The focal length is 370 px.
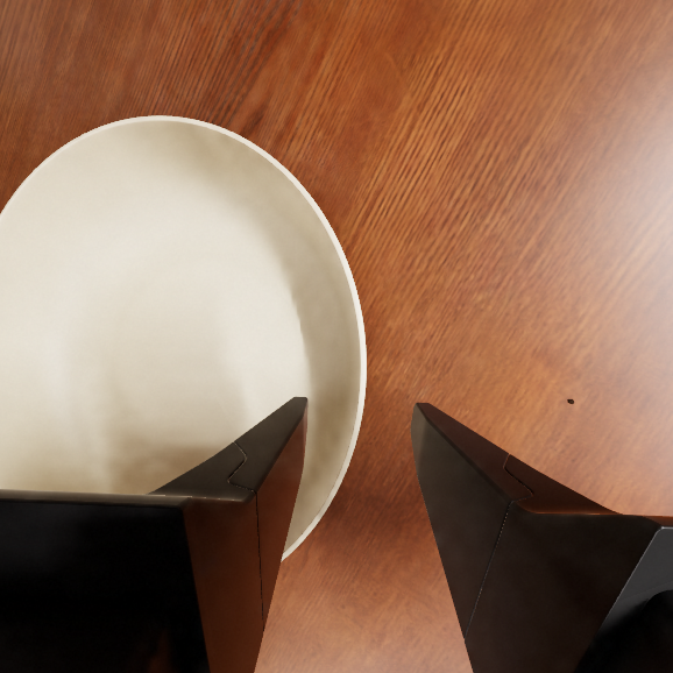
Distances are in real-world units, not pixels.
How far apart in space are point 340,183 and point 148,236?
10.7 centimetres

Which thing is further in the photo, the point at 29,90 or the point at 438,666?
the point at 29,90

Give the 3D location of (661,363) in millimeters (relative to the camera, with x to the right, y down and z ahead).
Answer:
(130, 13, 147)

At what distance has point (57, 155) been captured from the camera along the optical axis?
0.173 meters

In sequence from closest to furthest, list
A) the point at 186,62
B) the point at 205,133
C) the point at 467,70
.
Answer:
the point at 205,133, the point at 467,70, the point at 186,62

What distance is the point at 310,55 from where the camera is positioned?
19.9cm

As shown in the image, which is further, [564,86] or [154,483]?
[154,483]

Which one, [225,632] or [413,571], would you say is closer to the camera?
[225,632]

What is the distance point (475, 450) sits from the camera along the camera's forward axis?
7.5 cm

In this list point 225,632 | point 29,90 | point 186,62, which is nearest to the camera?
point 225,632

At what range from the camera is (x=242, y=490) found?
5.6cm

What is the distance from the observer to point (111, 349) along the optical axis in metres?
0.215

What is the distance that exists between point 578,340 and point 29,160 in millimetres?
326

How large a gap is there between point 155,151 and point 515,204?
6.28 inches

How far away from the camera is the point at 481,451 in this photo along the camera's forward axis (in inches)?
2.95

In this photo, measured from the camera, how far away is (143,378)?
208mm

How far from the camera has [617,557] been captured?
0.038 meters

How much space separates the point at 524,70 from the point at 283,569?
0.259m

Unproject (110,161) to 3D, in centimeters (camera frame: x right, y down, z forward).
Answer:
(-10.3, -7.7, 18.0)

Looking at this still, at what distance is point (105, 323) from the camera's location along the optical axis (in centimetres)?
21.6

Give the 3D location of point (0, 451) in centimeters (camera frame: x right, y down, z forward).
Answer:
(-16.9, 5.9, 18.1)

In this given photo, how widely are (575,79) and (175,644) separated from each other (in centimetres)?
22.1

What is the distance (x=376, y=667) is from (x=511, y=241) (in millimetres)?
213
